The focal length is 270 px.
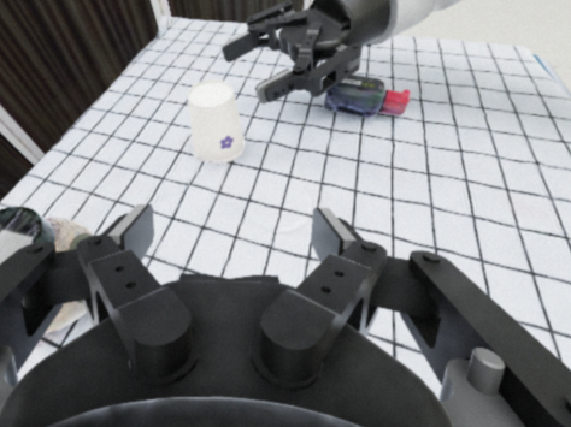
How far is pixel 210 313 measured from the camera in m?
0.072

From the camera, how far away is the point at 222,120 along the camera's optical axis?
281 millimetres

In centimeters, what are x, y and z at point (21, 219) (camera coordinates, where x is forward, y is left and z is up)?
(16.8, 20.0, -0.5)

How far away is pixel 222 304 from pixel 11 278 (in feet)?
0.206

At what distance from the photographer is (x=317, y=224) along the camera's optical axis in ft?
0.477

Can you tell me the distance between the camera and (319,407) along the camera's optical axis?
0.058m

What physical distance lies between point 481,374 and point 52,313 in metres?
0.121

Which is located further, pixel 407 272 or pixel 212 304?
pixel 407 272

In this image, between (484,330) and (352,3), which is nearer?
(484,330)

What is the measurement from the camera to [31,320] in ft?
0.265

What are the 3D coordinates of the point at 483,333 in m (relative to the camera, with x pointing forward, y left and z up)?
(0.081, -0.042, -0.025)

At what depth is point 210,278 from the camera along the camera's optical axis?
86 mm

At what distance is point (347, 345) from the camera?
0.234 ft

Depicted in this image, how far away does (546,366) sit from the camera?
0.075 m

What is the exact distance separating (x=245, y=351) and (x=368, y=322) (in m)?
0.054

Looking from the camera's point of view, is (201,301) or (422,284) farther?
(422,284)

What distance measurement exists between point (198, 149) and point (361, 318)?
286 millimetres

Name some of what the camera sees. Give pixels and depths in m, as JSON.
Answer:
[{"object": "paper cup", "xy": [201, 95], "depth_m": 0.274}, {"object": "dark bottle", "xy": [365, 104], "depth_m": 0.363}]
